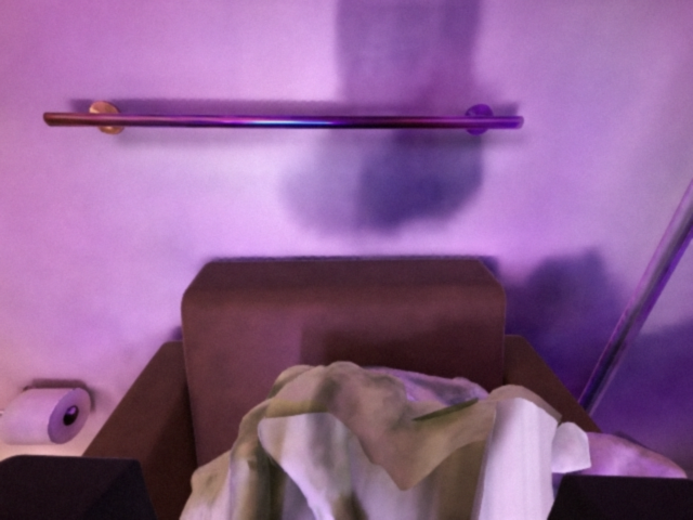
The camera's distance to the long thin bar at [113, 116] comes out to 17.2 inches.
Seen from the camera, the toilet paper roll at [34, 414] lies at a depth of 26.3 inches.
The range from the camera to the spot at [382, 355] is 20.3 inches.
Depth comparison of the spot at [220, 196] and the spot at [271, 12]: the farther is the spot at [220, 196].
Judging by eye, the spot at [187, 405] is 21.0 inches from the camera.
